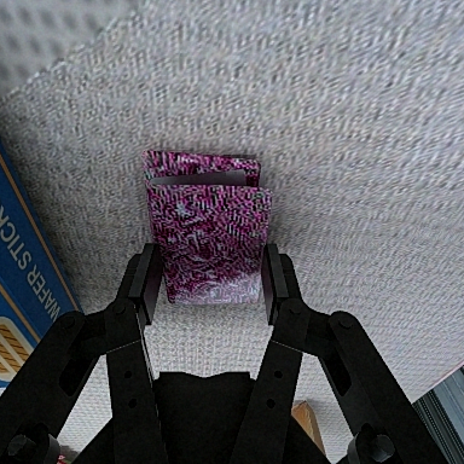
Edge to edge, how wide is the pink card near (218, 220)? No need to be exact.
Approximately 6 cm.
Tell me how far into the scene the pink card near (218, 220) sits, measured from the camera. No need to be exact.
The pink card near (218, 220) sits about 14 cm away.
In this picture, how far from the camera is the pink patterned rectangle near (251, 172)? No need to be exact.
The camera is 14 cm from the pink patterned rectangle near (251, 172).
